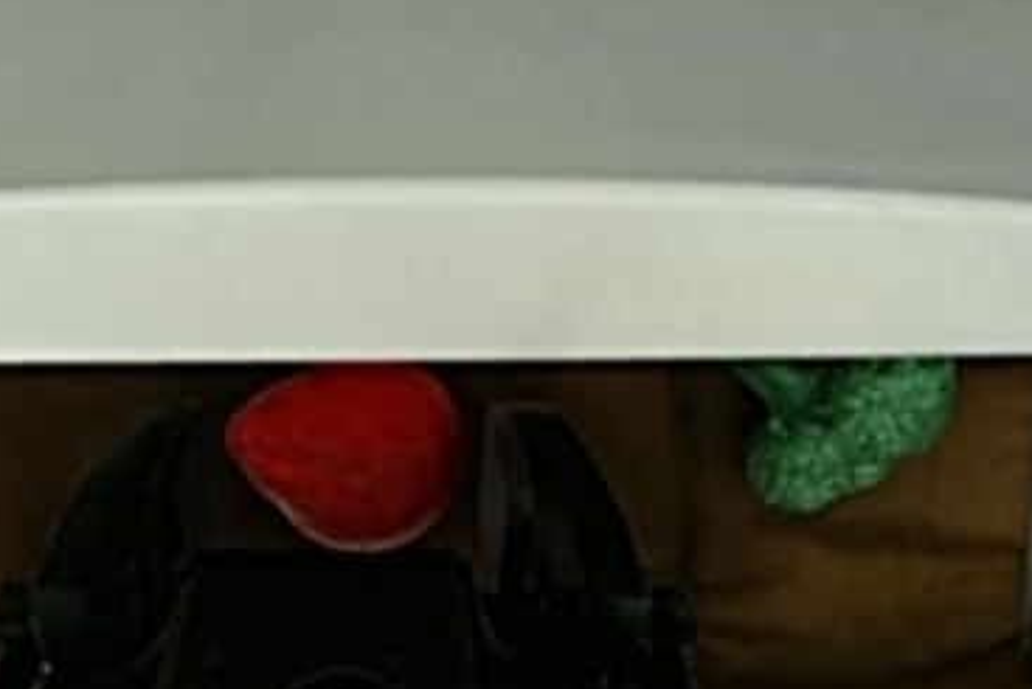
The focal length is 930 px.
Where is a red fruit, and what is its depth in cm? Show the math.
Location: (366, 473)
Opposite edges: (290, 377), (432, 519)
Size in pixels = √((432 - 290)² + (519 - 377)²) = 201 px
Actual size ≈ 3.3 cm
Depth = focal length · actual size / size in pixels = 930 · 3.3 / 201 = 15.3 cm
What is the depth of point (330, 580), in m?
0.087
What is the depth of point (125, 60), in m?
0.070
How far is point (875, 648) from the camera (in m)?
0.180
